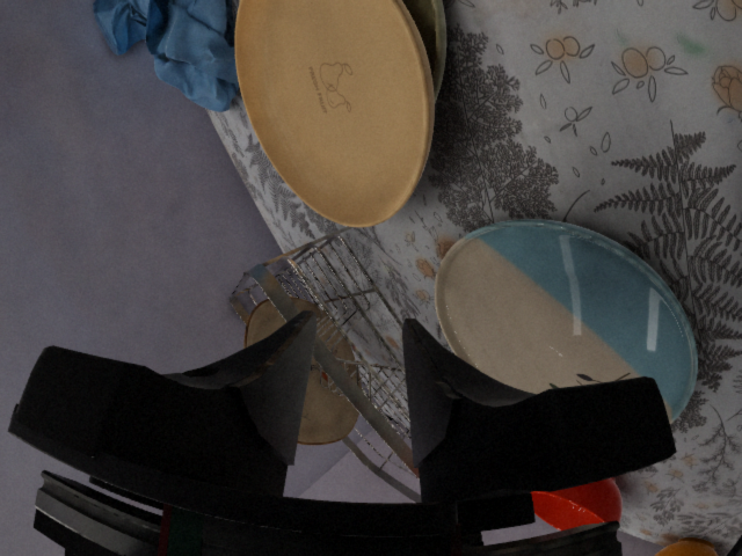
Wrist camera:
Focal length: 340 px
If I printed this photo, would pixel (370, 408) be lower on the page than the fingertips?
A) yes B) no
A)
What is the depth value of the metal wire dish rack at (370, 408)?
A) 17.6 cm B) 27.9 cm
B)
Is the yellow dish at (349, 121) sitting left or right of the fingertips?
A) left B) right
A)
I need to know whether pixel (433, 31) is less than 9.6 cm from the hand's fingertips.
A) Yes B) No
B)
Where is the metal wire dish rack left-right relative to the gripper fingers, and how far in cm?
0.4 cm right
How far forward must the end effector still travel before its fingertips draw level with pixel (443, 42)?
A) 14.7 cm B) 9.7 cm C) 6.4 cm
B)
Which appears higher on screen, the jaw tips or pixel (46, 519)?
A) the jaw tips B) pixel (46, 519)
A)
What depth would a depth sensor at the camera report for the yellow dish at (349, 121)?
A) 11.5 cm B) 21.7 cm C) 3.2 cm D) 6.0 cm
B)
